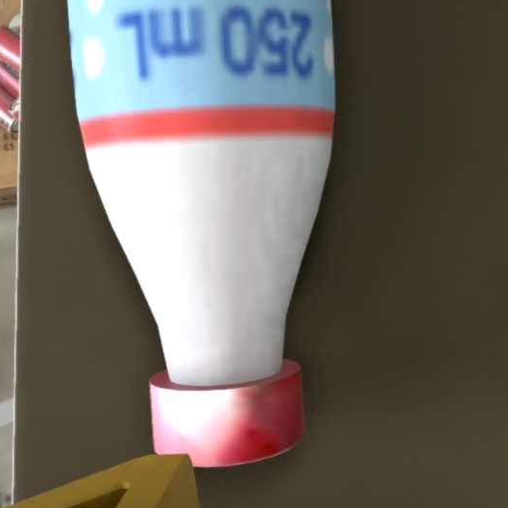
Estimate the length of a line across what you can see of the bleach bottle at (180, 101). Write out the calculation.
True size ≈ 4.2 cm
Opposite edges: (77, 108), (335, 92)
Apparent size = √((335 - 77)² + (108 - 92)²) = 258 px
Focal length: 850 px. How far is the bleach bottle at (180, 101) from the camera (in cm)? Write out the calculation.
Distance = focal length · true size / apparent size = 850 · 4.2 / 258 = 13.8 cm
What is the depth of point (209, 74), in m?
0.130
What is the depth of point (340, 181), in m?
0.170
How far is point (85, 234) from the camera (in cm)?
17.1
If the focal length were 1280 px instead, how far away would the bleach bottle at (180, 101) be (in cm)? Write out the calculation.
Distance = focal length · true size / apparent size = 1280 · 4.2 / 258 = 20.8 cm
